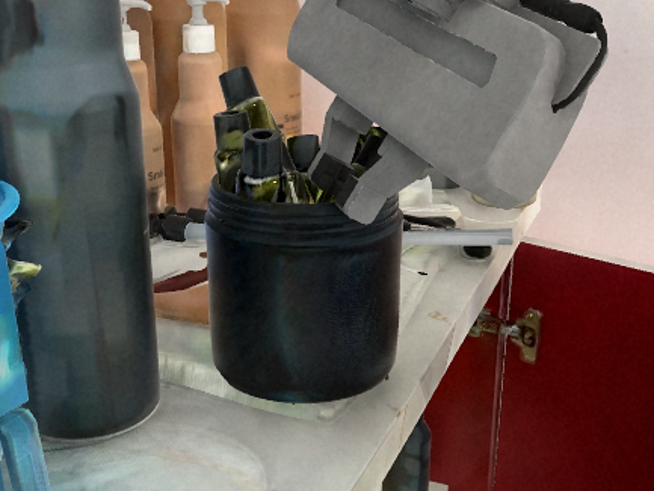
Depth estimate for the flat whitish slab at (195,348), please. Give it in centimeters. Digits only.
56.8
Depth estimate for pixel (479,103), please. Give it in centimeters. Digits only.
39.9
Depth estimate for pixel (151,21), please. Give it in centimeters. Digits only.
81.9
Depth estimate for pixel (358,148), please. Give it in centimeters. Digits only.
55.0
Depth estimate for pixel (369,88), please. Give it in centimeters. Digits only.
46.1
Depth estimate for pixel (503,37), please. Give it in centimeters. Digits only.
40.0
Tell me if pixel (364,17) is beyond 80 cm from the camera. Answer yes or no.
no
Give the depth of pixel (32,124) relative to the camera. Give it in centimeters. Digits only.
43.4
